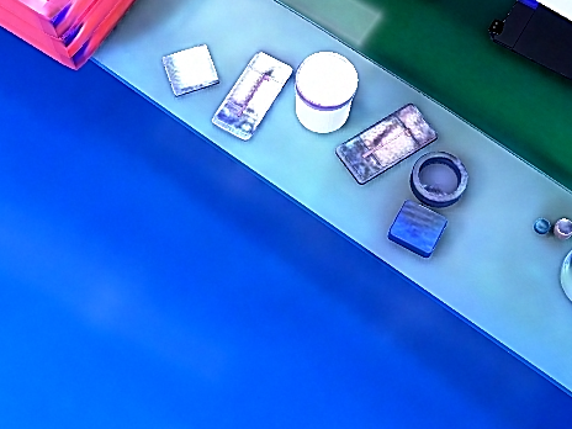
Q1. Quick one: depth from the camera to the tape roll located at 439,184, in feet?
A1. 6.4 feet

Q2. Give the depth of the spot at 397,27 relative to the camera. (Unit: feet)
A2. 6.8 feet

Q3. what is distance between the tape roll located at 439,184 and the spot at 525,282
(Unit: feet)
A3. 0.7 feet

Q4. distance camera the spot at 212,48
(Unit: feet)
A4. 6.7 feet

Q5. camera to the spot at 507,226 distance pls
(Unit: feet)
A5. 6.3 feet

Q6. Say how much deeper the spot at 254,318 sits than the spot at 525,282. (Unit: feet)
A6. 2.6 feet

